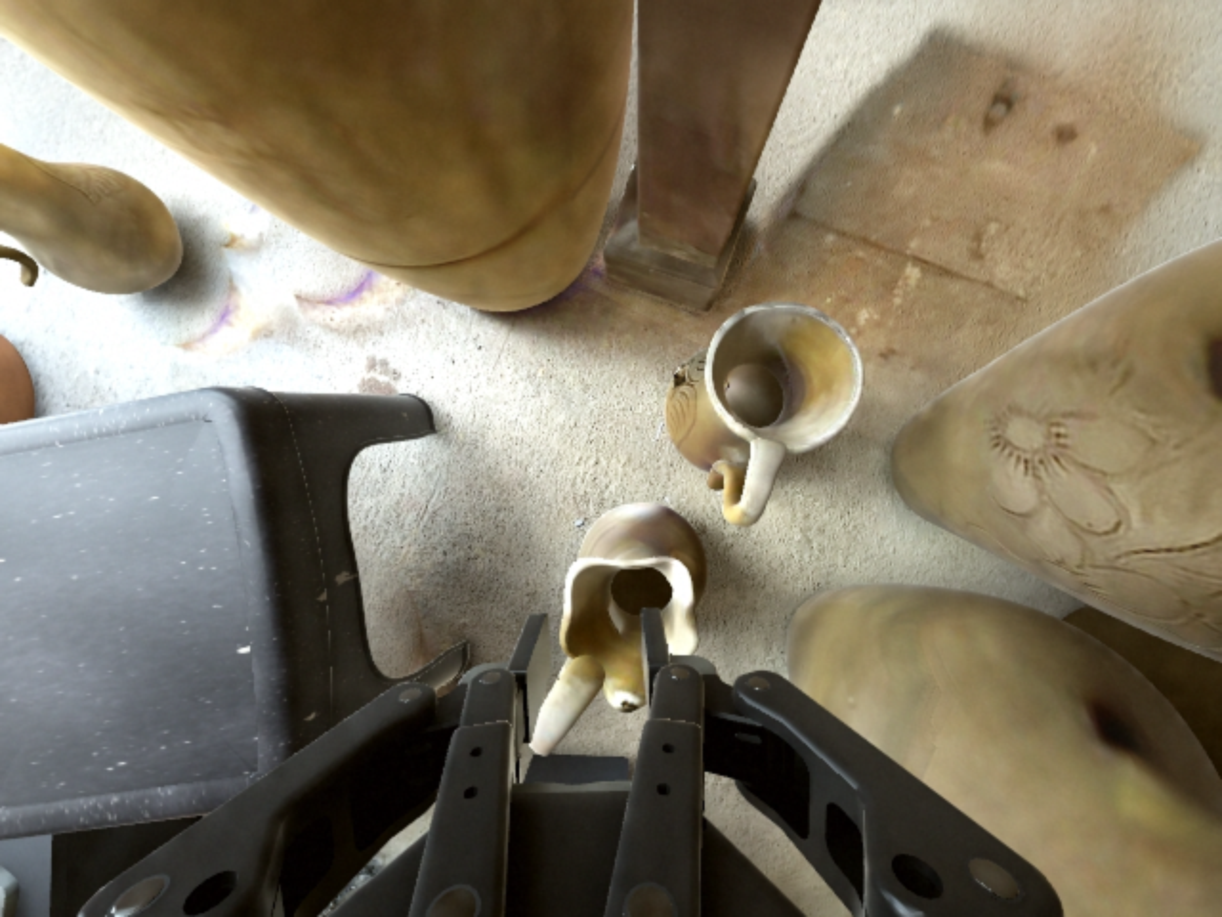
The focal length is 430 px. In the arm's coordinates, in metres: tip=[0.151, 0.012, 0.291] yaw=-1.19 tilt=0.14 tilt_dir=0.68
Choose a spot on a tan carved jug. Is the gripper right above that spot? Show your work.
Tan carved jug: at (718, 405)
Where the gripper would land: (624, 523)
Gap right in the image: about 0.086 m
Gap up in the image: about 0.110 m
Image right, in the arm's axes = (cos(yaw), sin(yaw)) = (cos(-1.19), sin(-1.19)) = (0.372, -0.928)
Image up, in the arm's axes = (-sin(yaw), cos(yaw)) = (0.928, 0.372)
Move = gap right * image right + gap up * image up = 0.086 * (0.372, -0.928) + 0.110 * (0.928, 0.372) = (0.134, -0.039) m
Target = tip + move = (0.151, 0.012) + (0.134, -0.039) = (0.285, -0.027) m
Length of the move = sqrt(0.134^2 + (-0.039)^2) = 0.140 m
Lined up (within 0.02 m)? 0.140 >= 0.02, so no
